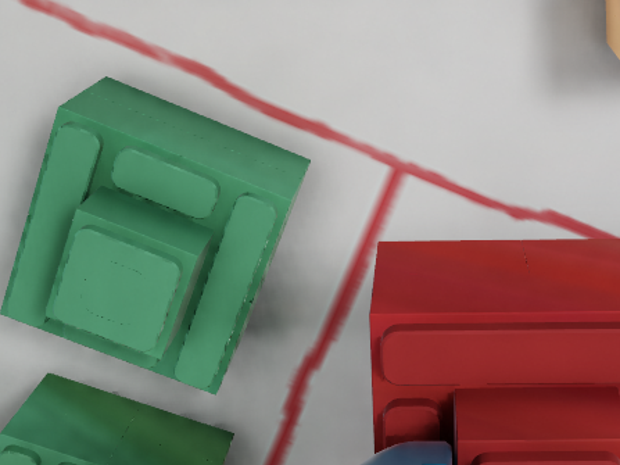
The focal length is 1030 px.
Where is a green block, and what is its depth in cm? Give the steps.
Pixel: (157, 192)
Edges: (100, 352), (193, 112)
Apparent size = √((193 - 100)² + (352 - 112)²) = 257 px
Physical size ≈ 3.6 cm
Distance = focal length · physical size / apparent size = 1030 · 3.6 / 257 = 14.4 cm
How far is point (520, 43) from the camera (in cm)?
14.7
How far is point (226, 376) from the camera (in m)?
0.169
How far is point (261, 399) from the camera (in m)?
0.170
